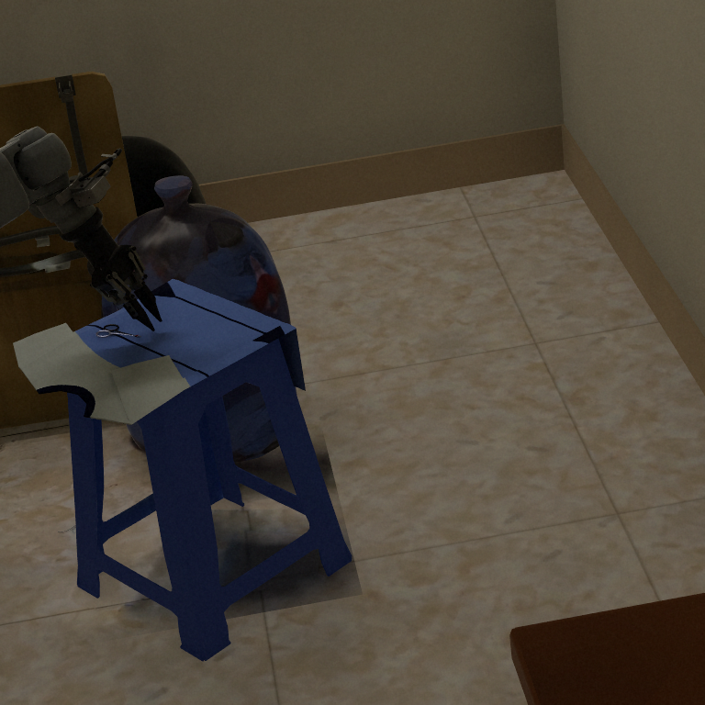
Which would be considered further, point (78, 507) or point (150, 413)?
point (78, 507)

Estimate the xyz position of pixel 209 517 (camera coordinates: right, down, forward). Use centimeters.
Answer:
(-21.4, 24.7, 274.6)

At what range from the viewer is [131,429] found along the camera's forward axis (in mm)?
3326

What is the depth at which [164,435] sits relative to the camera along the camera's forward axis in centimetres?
266.1

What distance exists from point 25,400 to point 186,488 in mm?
852

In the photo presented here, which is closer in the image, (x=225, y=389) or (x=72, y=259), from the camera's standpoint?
(x=225, y=389)

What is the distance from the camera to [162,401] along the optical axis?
2.610 metres

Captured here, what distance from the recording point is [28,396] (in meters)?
3.458

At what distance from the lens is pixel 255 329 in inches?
108.84

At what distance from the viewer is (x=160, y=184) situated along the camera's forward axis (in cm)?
312.9

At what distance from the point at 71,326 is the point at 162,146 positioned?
1.919ft

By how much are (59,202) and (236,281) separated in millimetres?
528

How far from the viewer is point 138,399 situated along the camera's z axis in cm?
262.2

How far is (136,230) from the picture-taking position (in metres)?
3.153

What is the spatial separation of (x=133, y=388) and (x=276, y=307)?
57.7 cm

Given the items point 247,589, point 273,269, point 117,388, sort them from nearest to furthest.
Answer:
1. point 117,388
2. point 247,589
3. point 273,269

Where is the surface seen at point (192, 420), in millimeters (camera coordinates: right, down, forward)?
(-235, 100, 2687)

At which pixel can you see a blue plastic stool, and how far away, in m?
(188,464), 2.698 m
